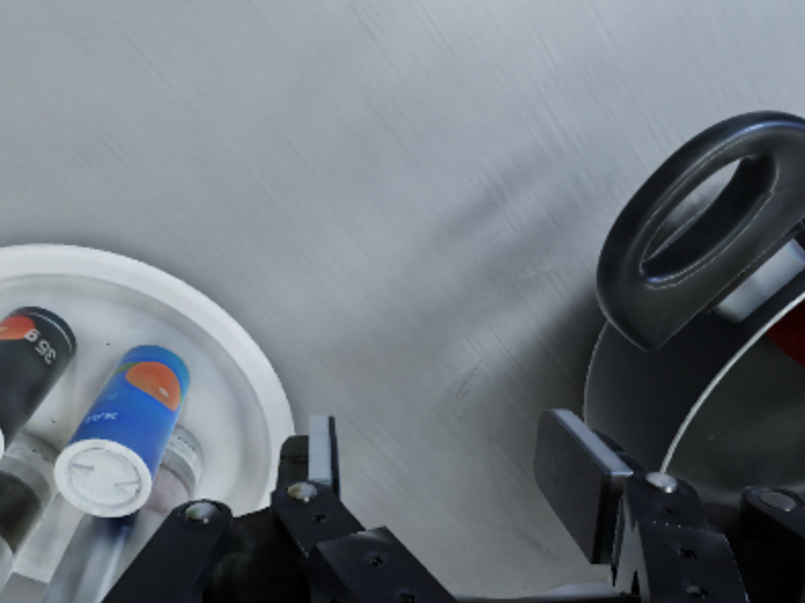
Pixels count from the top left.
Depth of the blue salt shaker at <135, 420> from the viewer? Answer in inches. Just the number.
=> 10.9
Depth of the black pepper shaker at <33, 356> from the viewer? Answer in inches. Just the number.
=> 11.6
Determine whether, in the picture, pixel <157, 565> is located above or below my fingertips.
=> below
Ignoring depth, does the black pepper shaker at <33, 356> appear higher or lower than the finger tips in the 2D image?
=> higher
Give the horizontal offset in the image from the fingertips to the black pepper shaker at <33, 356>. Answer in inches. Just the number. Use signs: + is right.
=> -6.4
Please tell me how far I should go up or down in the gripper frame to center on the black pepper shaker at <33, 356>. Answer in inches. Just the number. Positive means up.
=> -0.7
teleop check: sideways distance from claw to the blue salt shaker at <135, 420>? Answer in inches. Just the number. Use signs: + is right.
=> -4.3
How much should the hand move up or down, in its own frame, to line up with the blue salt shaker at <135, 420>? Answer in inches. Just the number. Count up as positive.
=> -1.5
